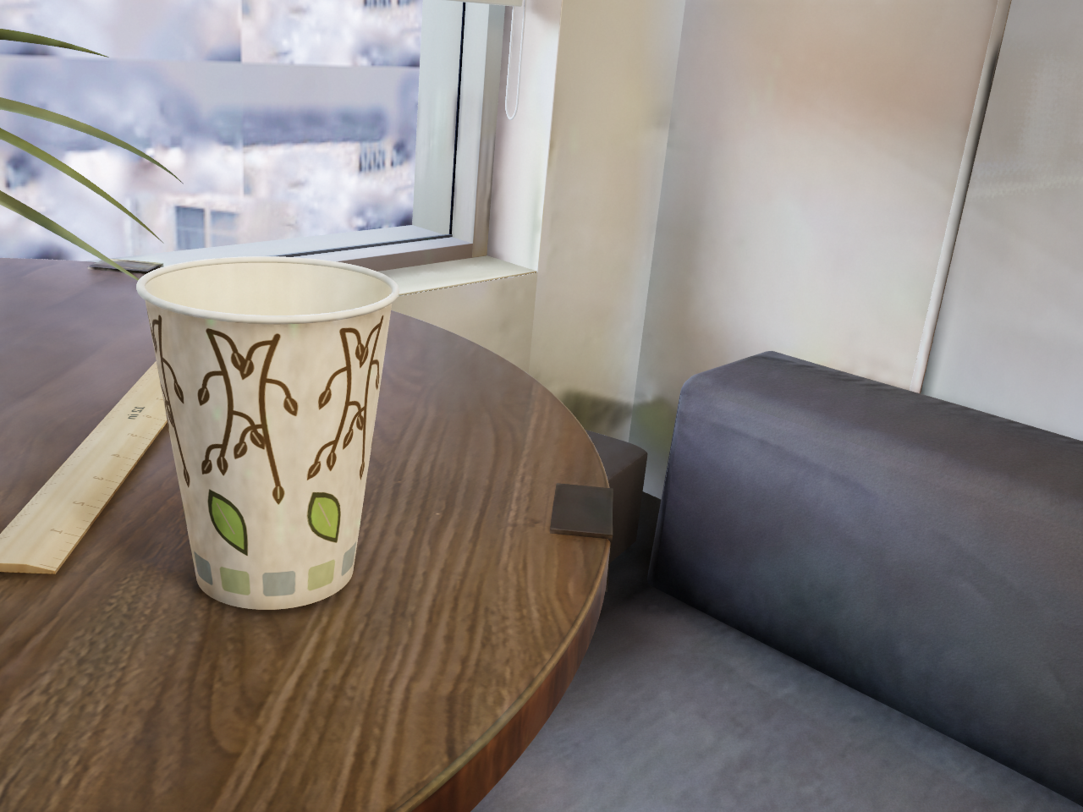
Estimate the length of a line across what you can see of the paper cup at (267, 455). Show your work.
Physical size ~ 13.3 cm
Edges: (267, 256), (267, 609)
Size in pixels = 609 - 256 = 353 px
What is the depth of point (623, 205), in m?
1.929
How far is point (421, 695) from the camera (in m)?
0.339
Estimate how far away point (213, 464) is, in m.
0.355
